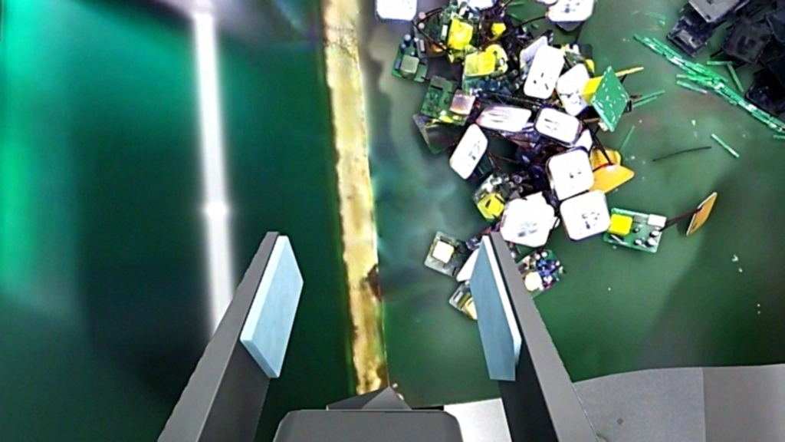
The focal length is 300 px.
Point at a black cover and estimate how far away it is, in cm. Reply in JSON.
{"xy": [681, 30], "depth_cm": 33.3}
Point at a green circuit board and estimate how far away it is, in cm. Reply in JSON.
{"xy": [609, 93], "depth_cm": 27.3}
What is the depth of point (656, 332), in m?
0.329
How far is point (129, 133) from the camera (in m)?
0.345
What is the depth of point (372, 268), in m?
0.334
